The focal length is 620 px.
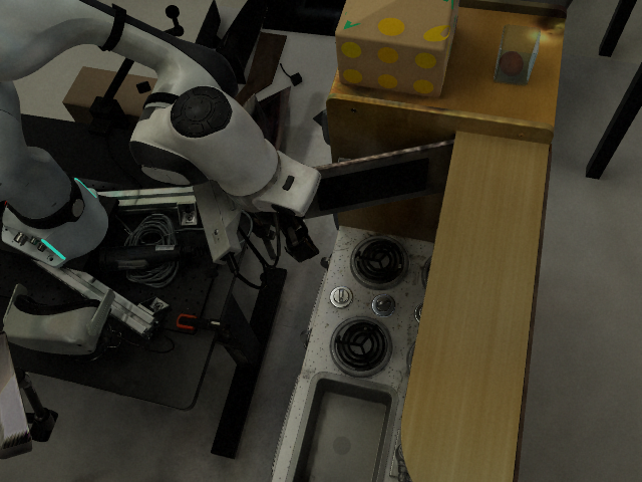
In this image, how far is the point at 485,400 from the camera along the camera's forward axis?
842mm

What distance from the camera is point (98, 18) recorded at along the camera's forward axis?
28.40 inches

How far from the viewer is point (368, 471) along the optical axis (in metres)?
1.270

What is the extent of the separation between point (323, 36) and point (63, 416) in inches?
67.29

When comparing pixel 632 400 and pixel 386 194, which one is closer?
pixel 386 194

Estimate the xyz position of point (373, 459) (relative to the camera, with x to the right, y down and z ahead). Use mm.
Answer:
(110, 454, 1280)

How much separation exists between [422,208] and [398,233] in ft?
0.458

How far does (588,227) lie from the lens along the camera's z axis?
203.1 cm

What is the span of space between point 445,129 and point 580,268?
1.136m

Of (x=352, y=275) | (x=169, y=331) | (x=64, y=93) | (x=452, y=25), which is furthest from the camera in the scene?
(x=64, y=93)

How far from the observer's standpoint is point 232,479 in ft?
5.784

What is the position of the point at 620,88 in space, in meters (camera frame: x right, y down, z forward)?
(1.107, -0.562, 2.276)

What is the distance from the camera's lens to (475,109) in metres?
1.042

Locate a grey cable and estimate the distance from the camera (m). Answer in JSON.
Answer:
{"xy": [166, 229], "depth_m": 1.296}

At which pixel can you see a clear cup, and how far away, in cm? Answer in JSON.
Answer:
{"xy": [517, 57], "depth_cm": 100.3}

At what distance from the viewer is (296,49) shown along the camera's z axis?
98.38 inches

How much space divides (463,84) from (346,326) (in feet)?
1.859

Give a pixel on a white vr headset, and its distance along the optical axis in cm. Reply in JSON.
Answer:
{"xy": [39, 333], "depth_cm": 107.7}

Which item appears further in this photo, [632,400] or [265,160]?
[632,400]

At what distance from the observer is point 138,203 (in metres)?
1.312
